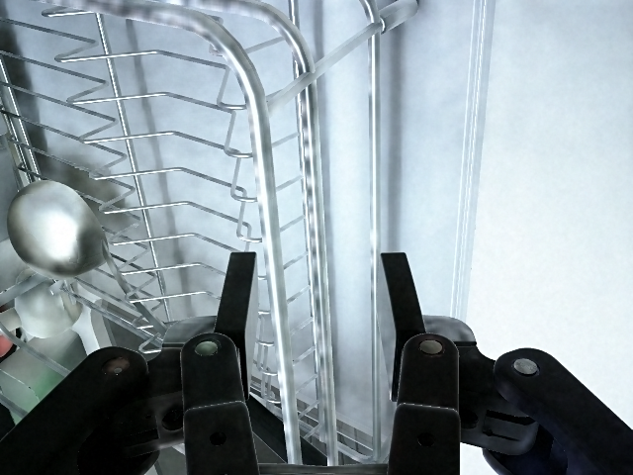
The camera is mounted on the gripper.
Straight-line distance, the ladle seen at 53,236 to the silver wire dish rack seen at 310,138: 294 mm.
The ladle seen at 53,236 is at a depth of 467 mm.
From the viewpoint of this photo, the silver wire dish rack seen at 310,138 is 239 mm away.
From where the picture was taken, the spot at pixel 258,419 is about 403 mm away.
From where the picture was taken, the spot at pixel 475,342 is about 153 mm away.
